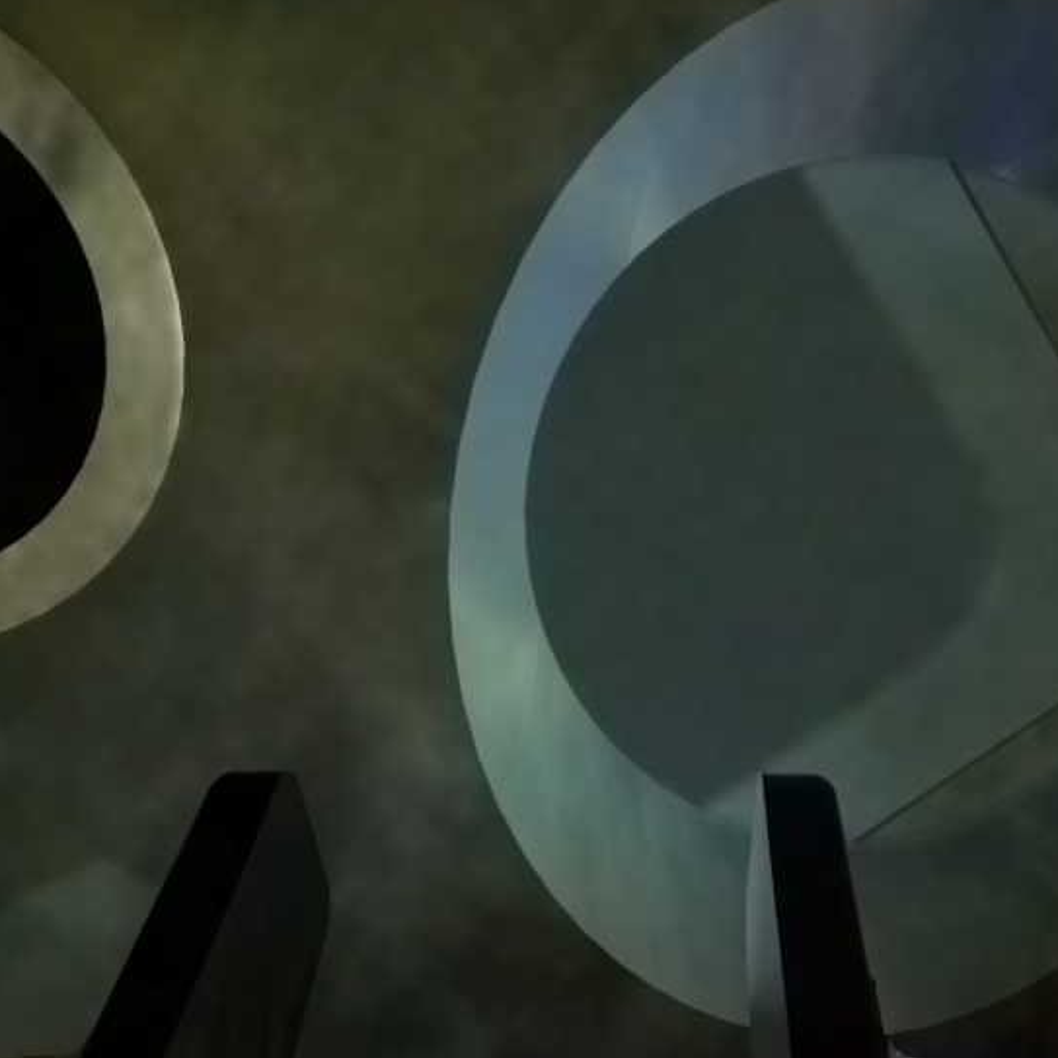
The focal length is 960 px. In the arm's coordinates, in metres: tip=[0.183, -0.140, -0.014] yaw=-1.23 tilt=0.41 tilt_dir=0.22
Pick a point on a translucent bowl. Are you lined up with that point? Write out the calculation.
Translucent bowl: pixel (901, 497)
Going straight down, the gripper lands at: (562, 649)
Offset right in the image ≈ 0.059 m
Offset up in the image ≈ 0.027 m
Image right, in the arm's axes = (cos(yaw), sin(yaw)) = (cos(-1.23), sin(-1.23)) = (0.334, -0.942)
Image up, in the arm's axes = (-sin(yaw), cos(yaw)) = (0.942, 0.334)
Move = offset right × image right + offset up × image up = 0.059 × (0.334, -0.942) + 0.027 × (0.942, 0.334) = (0.045, -0.047) m
Target = tip + move = (0.183, -0.140) + (0.045, -0.047) = (0.228, -0.187) m
Distance to move = √(0.045² + (-0.047)²) = 0.065 m
Lined up (within 0.02 m)? 0.065 ≥ 0.02, so no
